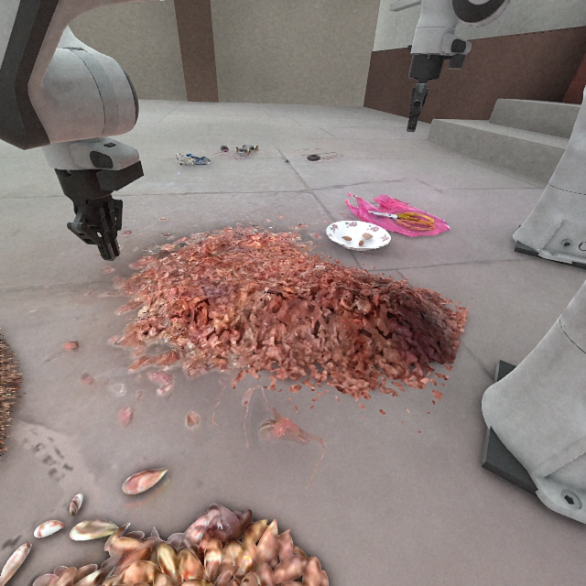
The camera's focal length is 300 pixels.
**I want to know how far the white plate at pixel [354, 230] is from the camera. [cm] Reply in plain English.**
78.7 cm, roughly.

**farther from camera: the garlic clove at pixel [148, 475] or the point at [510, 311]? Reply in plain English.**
The point at [510, 311], by depth.

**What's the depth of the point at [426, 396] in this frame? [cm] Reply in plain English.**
Depth: 39.2 cm.

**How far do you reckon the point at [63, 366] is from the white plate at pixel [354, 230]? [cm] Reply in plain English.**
Just about 65.6 cm.

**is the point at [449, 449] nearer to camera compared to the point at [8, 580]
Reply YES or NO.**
NO

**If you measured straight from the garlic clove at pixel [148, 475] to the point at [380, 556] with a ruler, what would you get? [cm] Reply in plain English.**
Around 22.1 cm, point to point.

